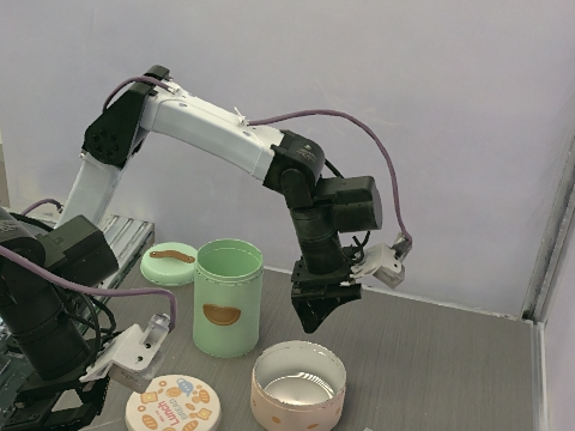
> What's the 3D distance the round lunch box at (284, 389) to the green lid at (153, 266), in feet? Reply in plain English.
A string stretched from the round lunch box at (284, 389) to the green lid at (153, 266) would measure 1.2 ft.
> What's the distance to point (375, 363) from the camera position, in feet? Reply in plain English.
Seen from the camera, point (375, 363) lies at a depth of 4.2 ft.
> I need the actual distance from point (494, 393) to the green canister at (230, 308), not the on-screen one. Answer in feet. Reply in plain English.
Point (494, 393) and the green canister at (230, 308) are 1.4 ft apart.
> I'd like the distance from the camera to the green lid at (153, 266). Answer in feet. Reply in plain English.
The green lid at (153, 266) appears at a camera distance of 4.7 ft.
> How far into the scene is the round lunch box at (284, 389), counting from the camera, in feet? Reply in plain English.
The z-distance from the camera to the round lunch box at (284, 389) is 4.0 ft.
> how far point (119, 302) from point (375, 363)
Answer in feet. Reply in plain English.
The vector from point (119, 302) to point (375, 363) has a length of 1.5 ft.
